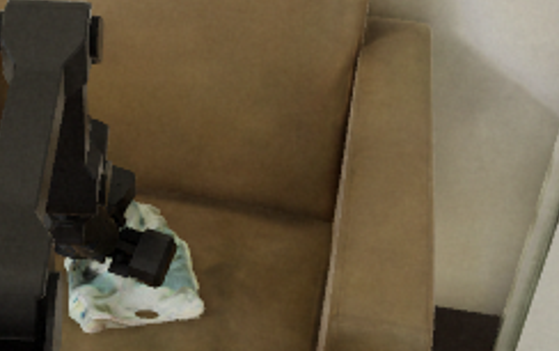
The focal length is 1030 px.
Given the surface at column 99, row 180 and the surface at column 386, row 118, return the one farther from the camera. The surface at column 386, row 118
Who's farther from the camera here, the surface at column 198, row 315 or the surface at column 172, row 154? The surface at column 172, row 154
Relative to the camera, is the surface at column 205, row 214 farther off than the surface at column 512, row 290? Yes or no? No
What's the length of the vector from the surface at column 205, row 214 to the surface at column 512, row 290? Approximately 0.68 m
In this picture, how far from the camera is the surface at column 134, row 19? Approximately 1.45 m
